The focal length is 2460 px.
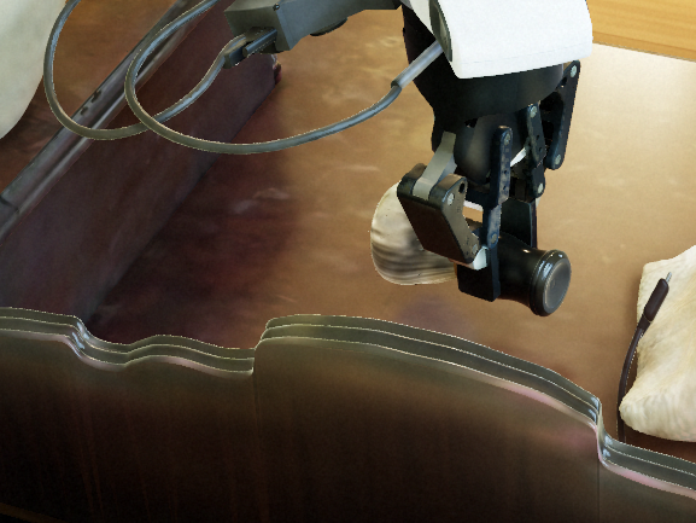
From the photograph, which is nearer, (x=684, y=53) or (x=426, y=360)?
(x=426, y=360)

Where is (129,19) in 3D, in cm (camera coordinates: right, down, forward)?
(-11.9, -13.1, 133.9)

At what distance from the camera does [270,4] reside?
115.9cm

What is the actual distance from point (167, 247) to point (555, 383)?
0.400 meters

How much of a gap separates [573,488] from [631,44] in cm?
199.9

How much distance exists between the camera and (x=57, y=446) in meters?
1.186

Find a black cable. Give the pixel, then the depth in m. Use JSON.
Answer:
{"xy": [655, 297], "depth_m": 1.250}

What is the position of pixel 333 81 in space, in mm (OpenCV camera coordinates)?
(-9, -109, 1491)

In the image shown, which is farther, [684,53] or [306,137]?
[684,53]

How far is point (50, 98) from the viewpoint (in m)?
1.156

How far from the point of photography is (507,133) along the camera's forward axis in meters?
1.204

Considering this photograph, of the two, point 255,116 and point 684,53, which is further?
point 684,53

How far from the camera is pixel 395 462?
1087mm

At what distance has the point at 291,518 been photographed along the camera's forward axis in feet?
3.749

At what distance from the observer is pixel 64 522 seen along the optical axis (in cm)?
123.5

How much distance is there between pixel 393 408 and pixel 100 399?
159 mm

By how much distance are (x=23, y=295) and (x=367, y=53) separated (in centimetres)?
33.8

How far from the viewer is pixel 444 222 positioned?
1189 millimetres
